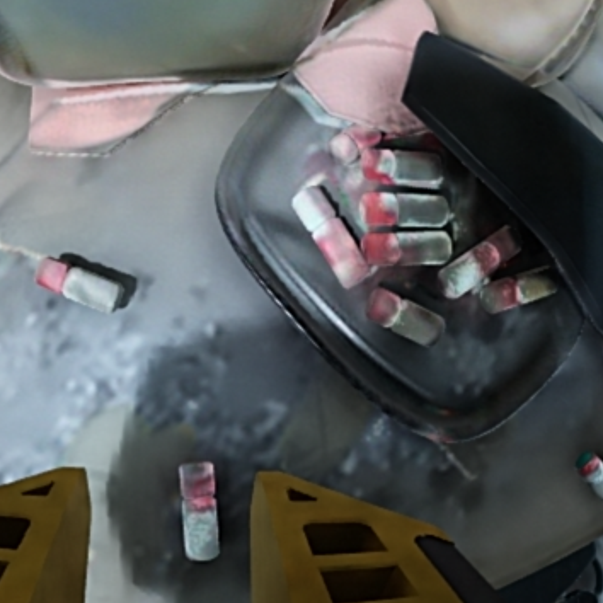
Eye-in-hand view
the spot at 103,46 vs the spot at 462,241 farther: The spot at 462,241.
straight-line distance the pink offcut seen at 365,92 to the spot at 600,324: 4 in.
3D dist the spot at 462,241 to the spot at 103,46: 4 in.
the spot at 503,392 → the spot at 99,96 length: 6 in.
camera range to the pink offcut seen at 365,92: 5 in.
